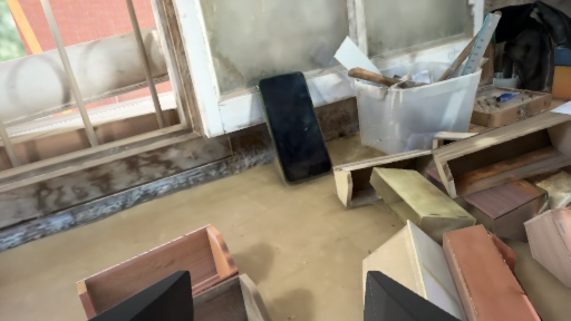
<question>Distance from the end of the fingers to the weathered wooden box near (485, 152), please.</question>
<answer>39.5cm</answer>
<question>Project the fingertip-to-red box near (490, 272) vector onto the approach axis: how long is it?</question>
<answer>16.4cm</answer>
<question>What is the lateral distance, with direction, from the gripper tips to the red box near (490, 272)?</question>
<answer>right by 15.4cm</answer>
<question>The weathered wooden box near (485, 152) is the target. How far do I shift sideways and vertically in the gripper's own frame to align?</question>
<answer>right by 22.1cm, down by 6.7cm</answer>
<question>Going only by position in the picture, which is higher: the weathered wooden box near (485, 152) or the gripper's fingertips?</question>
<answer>the weathered wooden box near (485, 152)</answer>
